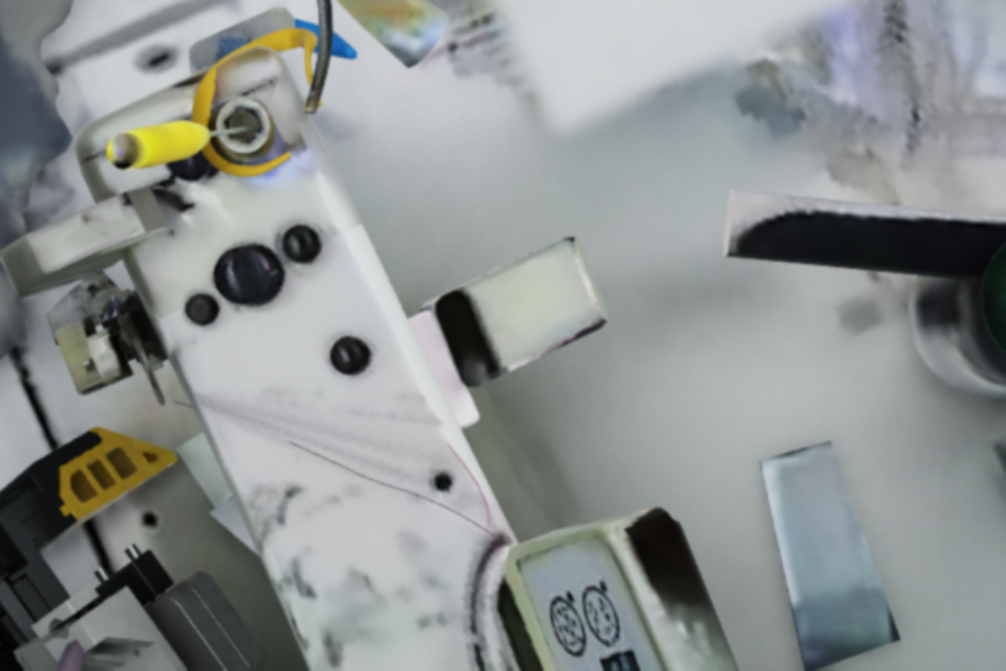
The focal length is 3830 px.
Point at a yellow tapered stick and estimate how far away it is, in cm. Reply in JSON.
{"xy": [168, 147], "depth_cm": 107.3}
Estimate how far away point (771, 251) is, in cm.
134.7
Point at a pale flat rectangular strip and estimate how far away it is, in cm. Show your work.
Pixel: (799, 480)
Edge pixels: (785, 453), (853, 656)
Size in the image = sqrt((853 - 785)^2 + (656 - 453)^2) = 214 px
Real size ≈ 7.9 cm
Distance = focal length * real size / size in the image = 3830 * 7.9 / 214 = 141.4 cm
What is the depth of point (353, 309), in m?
1.199
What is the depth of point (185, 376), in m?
1.200
